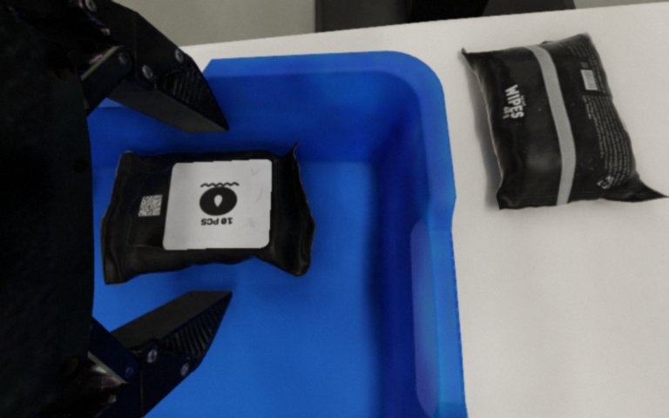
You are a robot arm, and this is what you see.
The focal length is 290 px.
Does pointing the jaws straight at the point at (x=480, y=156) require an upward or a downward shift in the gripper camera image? up
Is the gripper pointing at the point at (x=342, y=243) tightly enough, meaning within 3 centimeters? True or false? false
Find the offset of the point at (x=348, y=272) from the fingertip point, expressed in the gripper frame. right by 8.0 centimeters, down by 4.0 centimeters, forward by 0.7 centimeters
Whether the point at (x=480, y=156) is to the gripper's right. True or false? true
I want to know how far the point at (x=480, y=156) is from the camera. ~20.4 centimeters
